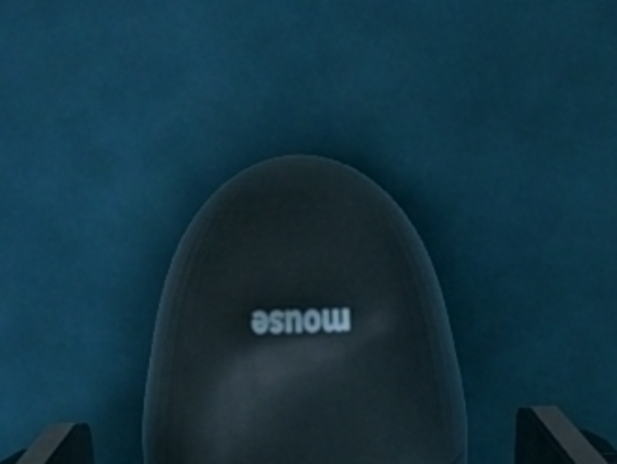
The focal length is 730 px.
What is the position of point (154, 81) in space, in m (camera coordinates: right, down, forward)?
(-0.032, -0.030, 0.155)

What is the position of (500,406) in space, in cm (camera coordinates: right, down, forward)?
(4.4, 4.0, 16.4)

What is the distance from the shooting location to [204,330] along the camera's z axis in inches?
5.08

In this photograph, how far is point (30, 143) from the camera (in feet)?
0.513

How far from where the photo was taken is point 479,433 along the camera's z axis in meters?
0.165

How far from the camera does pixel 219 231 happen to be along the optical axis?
138 mm

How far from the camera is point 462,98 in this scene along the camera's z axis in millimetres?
156

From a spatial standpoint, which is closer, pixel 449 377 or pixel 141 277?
pixel 449 377

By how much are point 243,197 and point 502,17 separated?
6.4 centimetres

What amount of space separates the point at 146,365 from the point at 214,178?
4.4 cm

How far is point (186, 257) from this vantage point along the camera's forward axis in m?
0.140

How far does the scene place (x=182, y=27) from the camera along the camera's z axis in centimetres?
15.4

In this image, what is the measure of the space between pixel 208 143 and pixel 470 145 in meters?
0.055

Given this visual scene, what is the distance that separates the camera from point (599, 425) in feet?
0.541

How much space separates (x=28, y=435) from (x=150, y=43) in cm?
9.1

